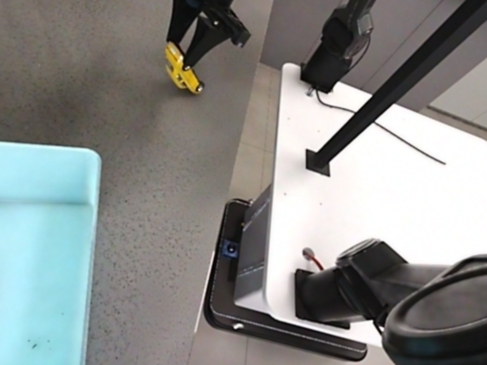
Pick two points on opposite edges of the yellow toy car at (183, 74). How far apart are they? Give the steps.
Actual size ~ 9.3 cm
Opposite edges: (166, 47), (195, 93)
Size in pixels = sqrt((195 - 166)**2 + (93 - 47)**2) = 54 px
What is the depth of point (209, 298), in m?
1.055
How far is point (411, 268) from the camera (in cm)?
25.4
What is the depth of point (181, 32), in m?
0.422
